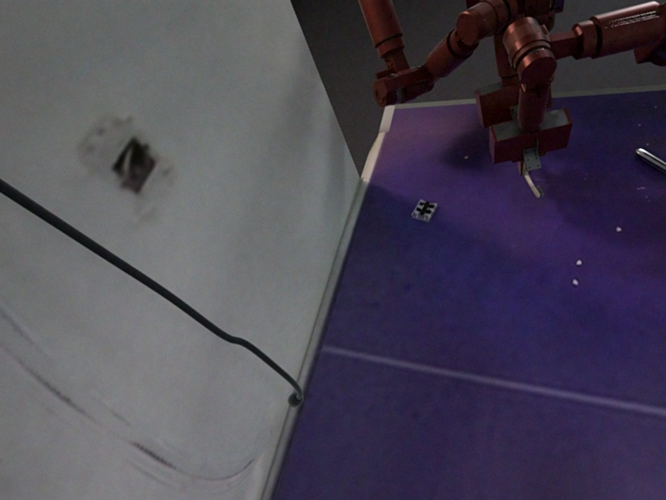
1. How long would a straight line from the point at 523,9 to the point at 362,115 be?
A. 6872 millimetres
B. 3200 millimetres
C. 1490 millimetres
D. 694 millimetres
C
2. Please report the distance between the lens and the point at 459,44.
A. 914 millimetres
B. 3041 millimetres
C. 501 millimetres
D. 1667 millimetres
A
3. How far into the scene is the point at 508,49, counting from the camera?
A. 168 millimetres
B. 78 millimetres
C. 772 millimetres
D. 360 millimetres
C
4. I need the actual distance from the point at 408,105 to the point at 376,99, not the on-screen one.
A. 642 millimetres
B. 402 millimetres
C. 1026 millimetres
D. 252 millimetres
D
